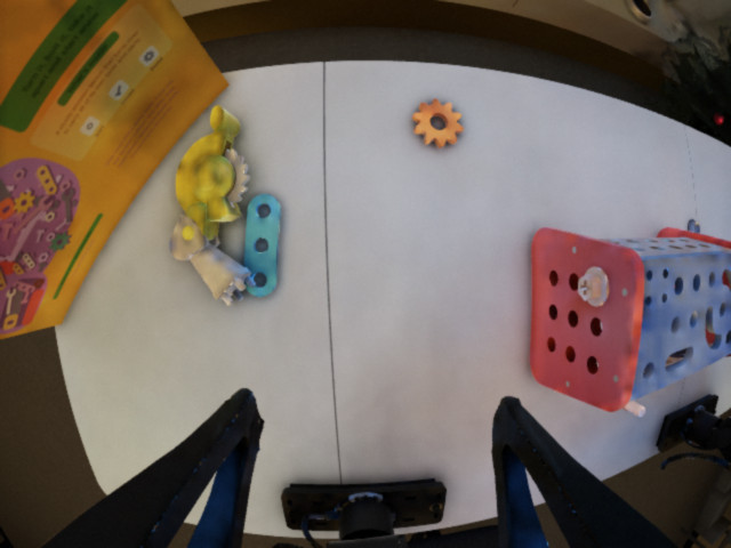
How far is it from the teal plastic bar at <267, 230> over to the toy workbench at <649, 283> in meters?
0.346 meters
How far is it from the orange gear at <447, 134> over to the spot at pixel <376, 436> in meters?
0.341 meters
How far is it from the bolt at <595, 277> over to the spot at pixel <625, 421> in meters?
0.349 meters
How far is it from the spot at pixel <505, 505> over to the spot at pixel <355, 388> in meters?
0.283 meters
